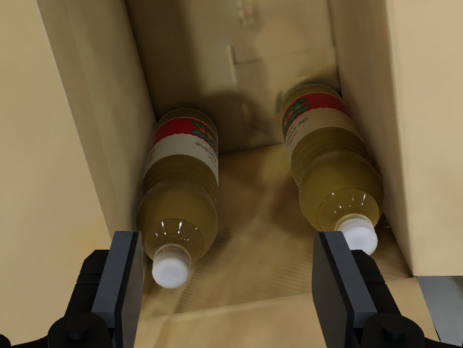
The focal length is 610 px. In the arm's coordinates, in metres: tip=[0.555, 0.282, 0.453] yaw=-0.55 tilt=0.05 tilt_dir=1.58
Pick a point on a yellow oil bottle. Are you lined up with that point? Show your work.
Yellow oil bottle: pixel (322, 177)
Where the gripper would land: (222, 7)
Error right in the image ≈ 0.087 m
Error up in the image ≈ -0.121 m
Image right, in the arm's axes = (cos(yaw), sin(yaw)) = (cos(-0.55), sin(-0.55)) = (0.853, -0.523)
Image up, in the arm's axes = (-sin(yaw), cos(yaw)) = (0.523, 0.853)
Move = error right · image right + error up · image up = 0.087 · (0.853, -0.523) + (-0.121) · (0.523, 0.853) = (0.011, -0.149) m
Target = tip + move = (0.555, 0.282) + (0.011, -0.149) = (0.566, 0.133) m
Length of the move = √(0.011² + (-0.149)²) = 0.149 m
Lined up (within 0.02 m)? 0.149 ≥ 0.02, so no
